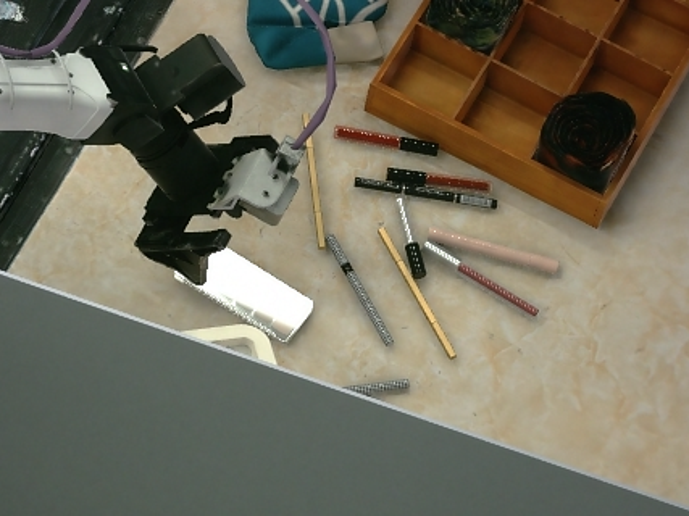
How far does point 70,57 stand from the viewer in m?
2.759

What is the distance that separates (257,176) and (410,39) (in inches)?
16.11

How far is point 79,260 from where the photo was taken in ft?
10.073

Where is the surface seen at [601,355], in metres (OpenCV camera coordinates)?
(0.248, 0.094, 3.087)

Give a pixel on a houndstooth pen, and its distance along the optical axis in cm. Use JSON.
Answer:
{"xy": [389, 384], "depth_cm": 303.2}

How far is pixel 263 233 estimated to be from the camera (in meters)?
3.111

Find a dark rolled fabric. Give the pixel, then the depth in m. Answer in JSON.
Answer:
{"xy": [605, 123], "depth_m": 3.139}

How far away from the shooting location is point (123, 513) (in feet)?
7.350

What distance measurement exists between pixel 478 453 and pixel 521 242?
3.866 feet

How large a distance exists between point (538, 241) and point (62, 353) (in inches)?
44.57

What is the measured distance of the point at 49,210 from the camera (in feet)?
10.152

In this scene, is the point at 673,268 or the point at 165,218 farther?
the point at 673,268

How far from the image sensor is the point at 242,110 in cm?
317.9

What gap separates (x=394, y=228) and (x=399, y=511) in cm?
107.7

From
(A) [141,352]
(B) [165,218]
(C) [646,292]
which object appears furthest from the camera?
(C) [646,292]

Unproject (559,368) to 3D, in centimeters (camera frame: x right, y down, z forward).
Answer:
(20.6, 10.6, 307.4)

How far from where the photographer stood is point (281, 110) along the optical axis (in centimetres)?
318.5

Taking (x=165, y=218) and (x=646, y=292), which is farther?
(x=646, y=292)

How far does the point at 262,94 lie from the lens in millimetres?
3192
